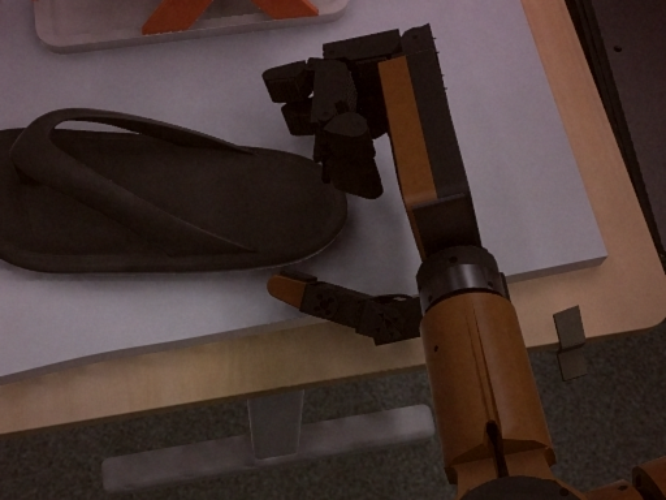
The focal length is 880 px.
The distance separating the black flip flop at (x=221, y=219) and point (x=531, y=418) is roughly 12.0 in.
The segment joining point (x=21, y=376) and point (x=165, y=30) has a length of 11.6 in.
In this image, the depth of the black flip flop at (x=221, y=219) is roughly 25.0 in.
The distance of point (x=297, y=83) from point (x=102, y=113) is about 5.5 in.
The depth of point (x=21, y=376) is 24.2 in.
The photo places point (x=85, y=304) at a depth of 24.7 in.
